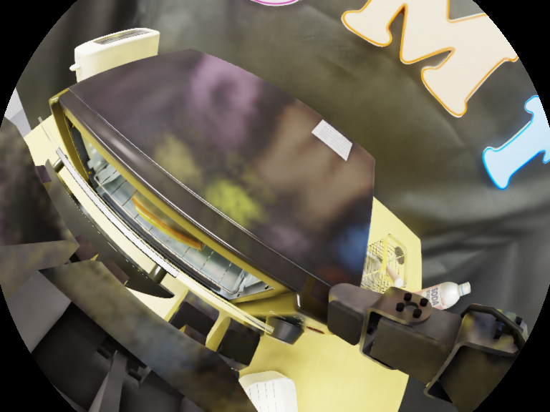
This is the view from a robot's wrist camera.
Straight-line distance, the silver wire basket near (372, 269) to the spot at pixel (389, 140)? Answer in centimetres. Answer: 34.8 centimetres.
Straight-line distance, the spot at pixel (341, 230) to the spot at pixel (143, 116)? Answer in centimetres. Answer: 18.2 centimetres.
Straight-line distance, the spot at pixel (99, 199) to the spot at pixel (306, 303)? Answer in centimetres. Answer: 14.1 centimetres.
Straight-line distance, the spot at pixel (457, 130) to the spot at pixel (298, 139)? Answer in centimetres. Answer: 48.3 centimetres.
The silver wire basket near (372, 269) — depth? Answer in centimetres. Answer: 40.8 centimetres.
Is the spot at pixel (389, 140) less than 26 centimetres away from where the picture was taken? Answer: No.
